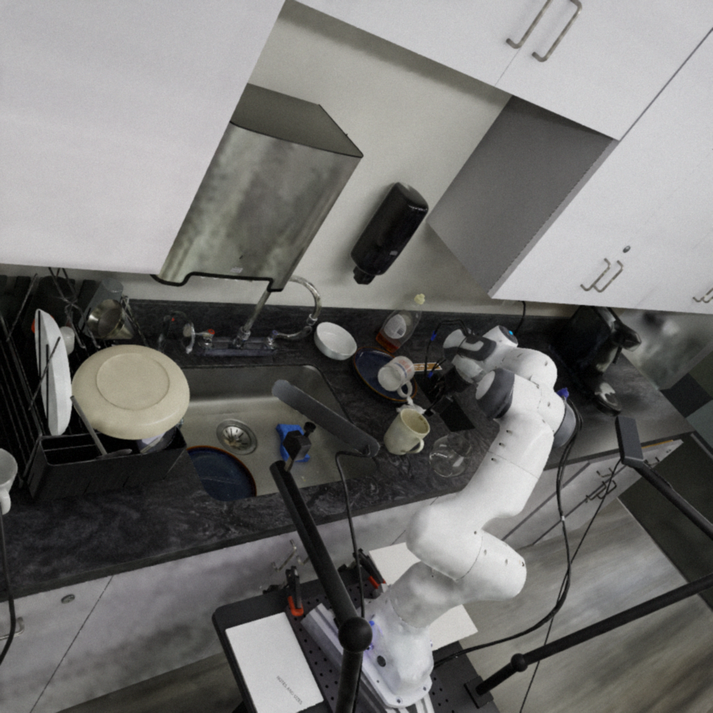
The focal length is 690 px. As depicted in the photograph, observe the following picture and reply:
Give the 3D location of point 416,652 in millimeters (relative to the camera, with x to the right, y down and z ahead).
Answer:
(124, 609, 1425)

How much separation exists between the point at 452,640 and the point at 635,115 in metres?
1.300

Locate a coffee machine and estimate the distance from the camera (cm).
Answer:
[598,349], 278.9 cm

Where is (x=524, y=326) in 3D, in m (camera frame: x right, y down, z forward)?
(0.698, -0.126, 2.877)

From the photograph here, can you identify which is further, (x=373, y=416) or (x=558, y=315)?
(x=558, y=315)

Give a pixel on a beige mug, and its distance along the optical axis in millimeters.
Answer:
(402, 428), 1855 millimeters

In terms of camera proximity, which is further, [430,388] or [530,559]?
[530,559]

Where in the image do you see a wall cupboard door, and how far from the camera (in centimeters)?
(640, 180), 175.6 centimeters

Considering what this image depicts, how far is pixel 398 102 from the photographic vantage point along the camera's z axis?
1.602 m

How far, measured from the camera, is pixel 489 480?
4.331ft

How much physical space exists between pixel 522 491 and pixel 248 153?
31.69 inches

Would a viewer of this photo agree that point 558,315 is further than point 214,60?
Yes

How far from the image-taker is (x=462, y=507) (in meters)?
1.312

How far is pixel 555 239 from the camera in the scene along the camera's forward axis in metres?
1.768

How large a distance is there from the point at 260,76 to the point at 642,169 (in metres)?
0.969

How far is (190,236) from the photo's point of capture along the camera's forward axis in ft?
4.356

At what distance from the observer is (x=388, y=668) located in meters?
1.424

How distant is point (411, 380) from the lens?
217.9cm

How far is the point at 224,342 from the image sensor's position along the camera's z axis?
183.7 cm

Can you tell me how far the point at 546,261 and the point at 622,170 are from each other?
0.950 ft
